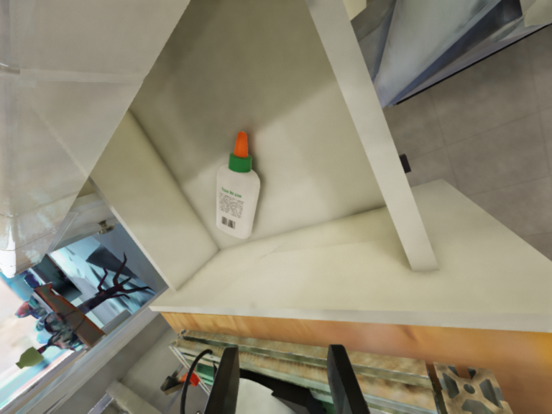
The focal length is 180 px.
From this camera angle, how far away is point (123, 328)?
1.209m

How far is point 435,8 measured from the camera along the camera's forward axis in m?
0.105

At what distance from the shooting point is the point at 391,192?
0.303 feet

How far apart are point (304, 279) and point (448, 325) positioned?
0.279ft

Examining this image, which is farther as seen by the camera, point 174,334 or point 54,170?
point 174,334

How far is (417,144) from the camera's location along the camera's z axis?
0.731 m

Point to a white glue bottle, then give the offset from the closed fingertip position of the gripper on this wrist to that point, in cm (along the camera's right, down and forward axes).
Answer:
[244,196], offset (-4.3, -8.8, 13.6)

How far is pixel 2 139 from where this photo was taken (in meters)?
0.072

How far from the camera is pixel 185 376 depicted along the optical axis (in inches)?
15.31

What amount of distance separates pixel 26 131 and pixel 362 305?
0.176 metres

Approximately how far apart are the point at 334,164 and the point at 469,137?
830 millimetres

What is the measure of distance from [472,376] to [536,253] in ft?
0.502

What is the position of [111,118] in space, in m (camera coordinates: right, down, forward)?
(-0.089, -0.048, 0.097)

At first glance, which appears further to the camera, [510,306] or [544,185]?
[544,185]

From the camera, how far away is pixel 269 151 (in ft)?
0.705

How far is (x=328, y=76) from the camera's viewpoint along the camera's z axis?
6.37 inches

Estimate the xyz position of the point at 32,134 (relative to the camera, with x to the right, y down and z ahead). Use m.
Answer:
(-0.103, -0.031, 0.076)
